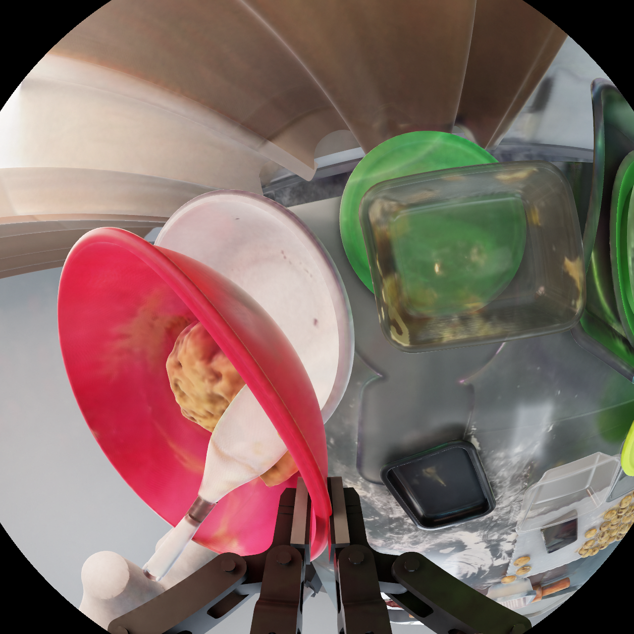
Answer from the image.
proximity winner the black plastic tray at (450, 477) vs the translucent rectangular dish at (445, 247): translucent rectangular dish
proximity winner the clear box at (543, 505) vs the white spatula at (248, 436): white spatula
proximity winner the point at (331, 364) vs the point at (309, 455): point at (309, 455)
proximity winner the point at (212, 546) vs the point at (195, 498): point at (212, 546)
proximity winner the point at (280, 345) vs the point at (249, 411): point at (280, 345)
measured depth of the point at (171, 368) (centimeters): 18
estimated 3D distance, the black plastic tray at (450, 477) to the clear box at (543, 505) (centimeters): 21
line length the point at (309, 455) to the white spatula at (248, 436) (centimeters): 9
